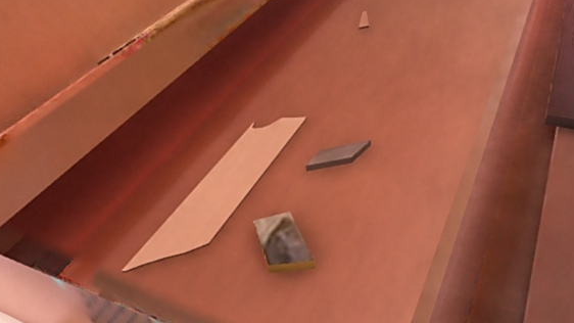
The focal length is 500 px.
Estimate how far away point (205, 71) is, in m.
0.265
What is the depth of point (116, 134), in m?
0.229
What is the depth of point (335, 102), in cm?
23.0
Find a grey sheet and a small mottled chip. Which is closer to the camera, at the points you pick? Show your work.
Grey sheet: at (569, 106), depth ≈ 33.4 cm
Small mottled chip: at (293, 250), depth ≈ 16.1 cm
Depths: 16.1 < 33.4
Closer: small mottled chip
